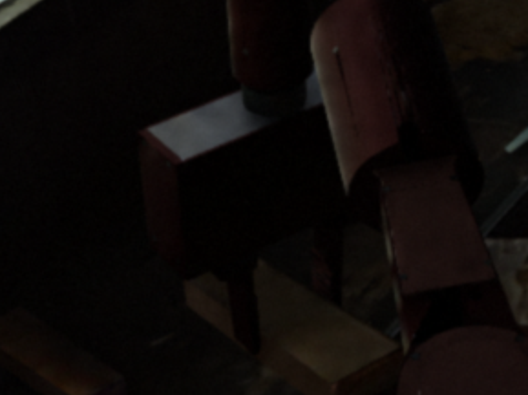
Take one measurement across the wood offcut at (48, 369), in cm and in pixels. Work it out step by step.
Actual size ≈ 4.6 cm
Edge pixels: (35, 389), (69, 339)
Apparent size = √((69 − 35)² + (389 − 339)²) = 60 px
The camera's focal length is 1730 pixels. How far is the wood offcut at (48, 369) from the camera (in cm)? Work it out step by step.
Distance = focal length × actual size / apparent size = 1730 × 4.6 / 60 = 132.6 cm
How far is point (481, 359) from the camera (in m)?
0.659
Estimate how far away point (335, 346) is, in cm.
104.1
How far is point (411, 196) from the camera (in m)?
0.727
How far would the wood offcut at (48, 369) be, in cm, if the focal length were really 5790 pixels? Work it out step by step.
Distance = focal length × actual size / apparent size = 5790 × 4.6 / 60 = 443.9 cm
